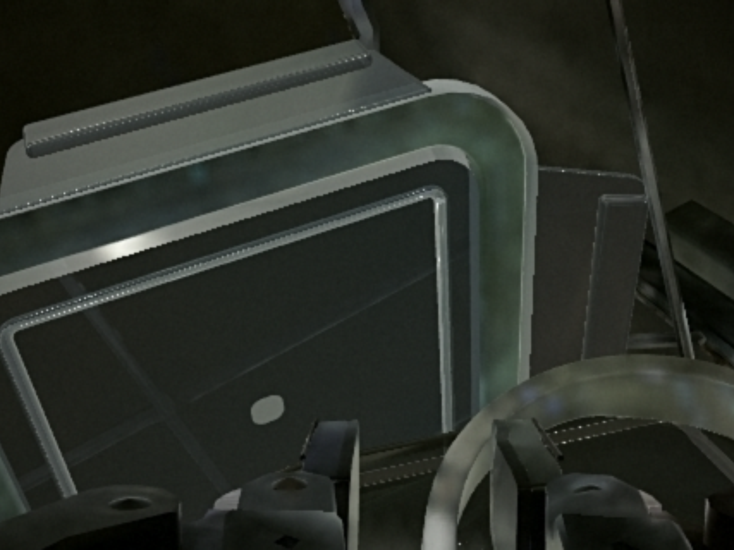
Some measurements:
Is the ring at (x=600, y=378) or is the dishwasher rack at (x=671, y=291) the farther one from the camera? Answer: dishwasher rack
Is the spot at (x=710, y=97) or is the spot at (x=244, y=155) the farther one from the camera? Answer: spot at (x=710, y=97)
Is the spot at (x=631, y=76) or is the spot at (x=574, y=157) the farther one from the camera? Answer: spot at (x=574, y=157)
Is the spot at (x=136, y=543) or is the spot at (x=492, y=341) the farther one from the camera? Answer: spot at (x=492, y=341)
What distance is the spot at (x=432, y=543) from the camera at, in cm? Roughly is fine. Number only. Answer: 14
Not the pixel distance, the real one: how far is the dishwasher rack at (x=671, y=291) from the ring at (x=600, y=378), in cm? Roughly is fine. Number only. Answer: 4
